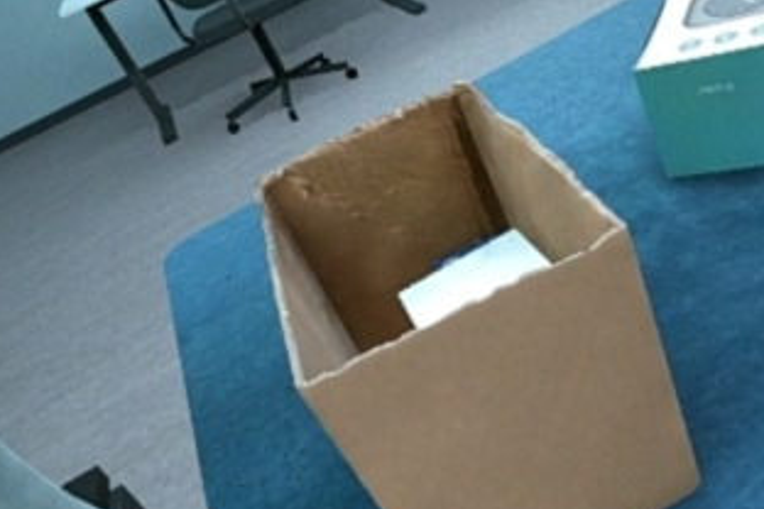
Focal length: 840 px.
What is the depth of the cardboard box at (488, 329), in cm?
33.1
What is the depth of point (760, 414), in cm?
43.5
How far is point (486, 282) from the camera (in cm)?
48.7
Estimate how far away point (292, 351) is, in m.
0.345
